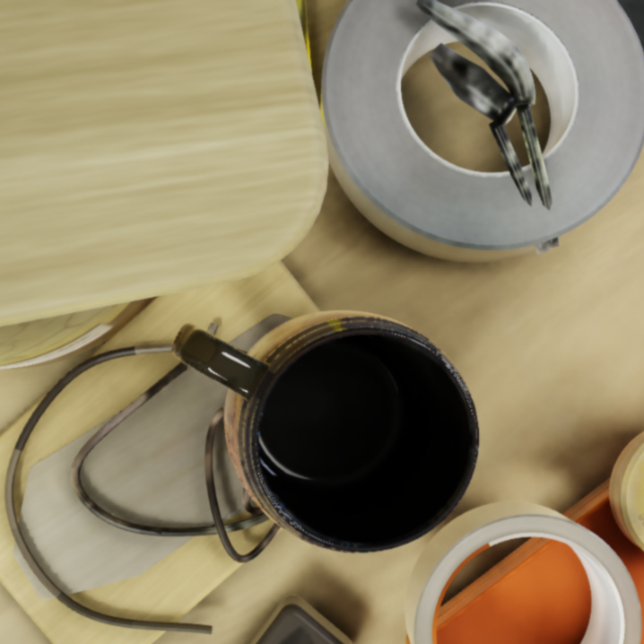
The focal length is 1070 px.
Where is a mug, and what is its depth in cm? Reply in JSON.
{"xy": [337, 413], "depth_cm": 48.3}
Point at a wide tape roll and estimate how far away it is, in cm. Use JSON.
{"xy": [612, 630], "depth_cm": 44.8}
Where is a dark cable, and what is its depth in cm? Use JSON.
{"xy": [48, 586], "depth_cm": 48.0}
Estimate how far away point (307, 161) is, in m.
0.22
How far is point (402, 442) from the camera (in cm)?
48.8
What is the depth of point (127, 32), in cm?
21.9
